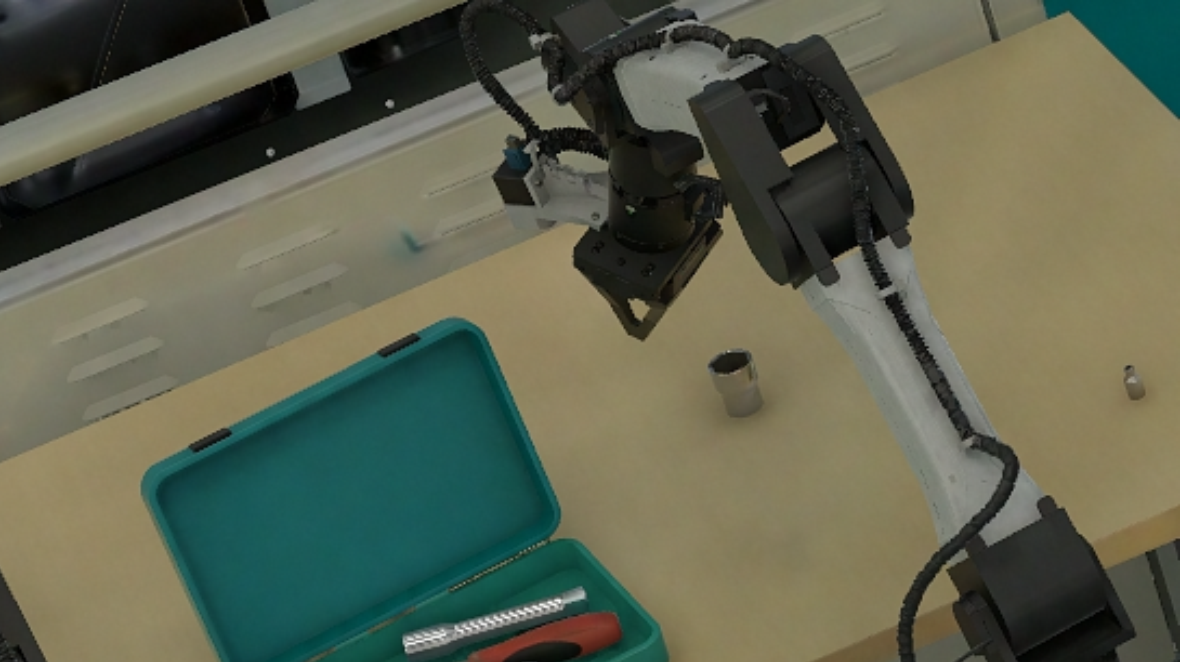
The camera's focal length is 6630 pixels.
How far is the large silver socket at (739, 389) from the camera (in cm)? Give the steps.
Physical span ≈ 4.8 cm
Opposite edges: (726, 350), (748, 417)
Span in pixels = √((748 − 726)² + (417 − 350)²) = 71 px
Distance from the camera = focal length × physical span / span in pixels = 6630 × 4.8 / 71 = 448.2 cm
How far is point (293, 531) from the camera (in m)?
4.38
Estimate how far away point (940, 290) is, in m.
4.56
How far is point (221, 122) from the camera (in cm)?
484.8
